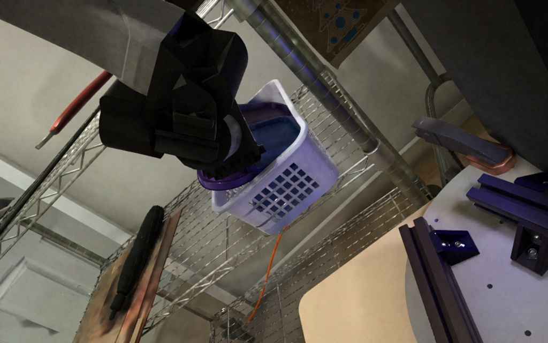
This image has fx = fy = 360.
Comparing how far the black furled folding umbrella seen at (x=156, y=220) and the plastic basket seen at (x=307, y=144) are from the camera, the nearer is the plastic basket.
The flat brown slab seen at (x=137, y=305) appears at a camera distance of 77 centimetres.
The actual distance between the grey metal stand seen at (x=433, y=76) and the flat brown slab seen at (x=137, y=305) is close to 105 centimetres.
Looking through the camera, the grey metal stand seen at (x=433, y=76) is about 113 centimetres away.
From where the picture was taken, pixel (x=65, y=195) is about 119 centimetres away.
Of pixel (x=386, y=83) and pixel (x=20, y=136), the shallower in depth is pixel (x=20, y=136).
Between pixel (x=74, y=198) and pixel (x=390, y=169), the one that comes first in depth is pixel (x=390, y=169).
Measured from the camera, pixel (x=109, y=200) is 125 centimetres away.
